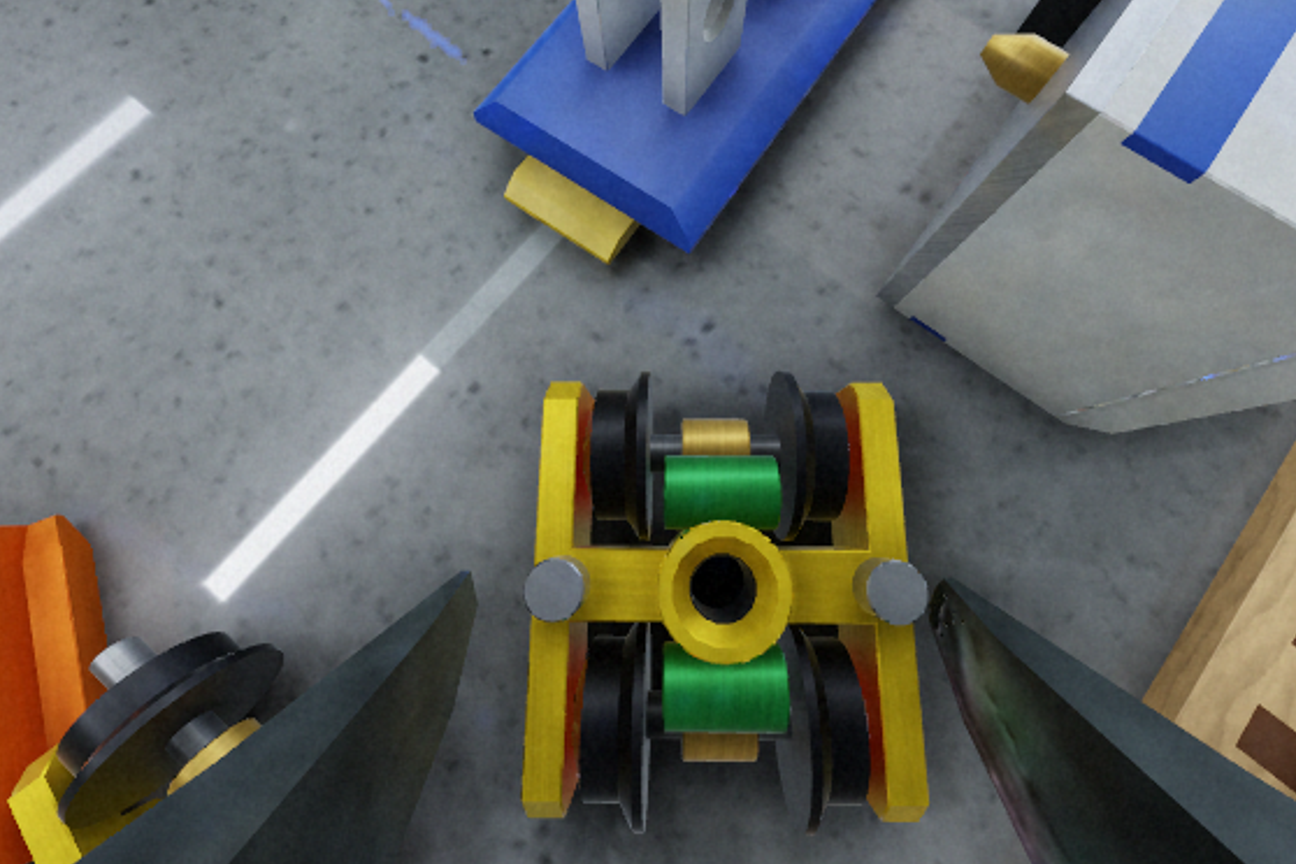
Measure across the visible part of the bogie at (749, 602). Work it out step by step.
True span ≈ 5.8 cm
Endpoints: (525, 600), (926, 605)
Span in the image = sqrt((926 - 525)^2 + (605 - 600)^2) = 401 px
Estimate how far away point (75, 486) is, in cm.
11.4
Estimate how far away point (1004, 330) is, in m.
0.103
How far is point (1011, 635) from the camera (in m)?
0.072
